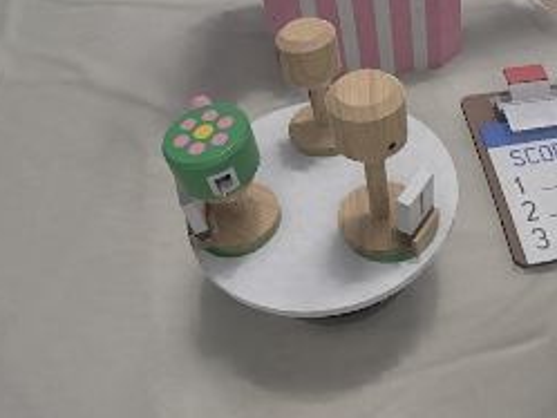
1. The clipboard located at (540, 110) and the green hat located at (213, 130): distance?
Close to 307 mm.
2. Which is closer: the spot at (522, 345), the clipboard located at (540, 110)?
Going with the spot at (522, 345).
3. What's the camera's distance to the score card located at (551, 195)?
Its depth is about 374 mm.
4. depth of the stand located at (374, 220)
I'd say 304 mm.
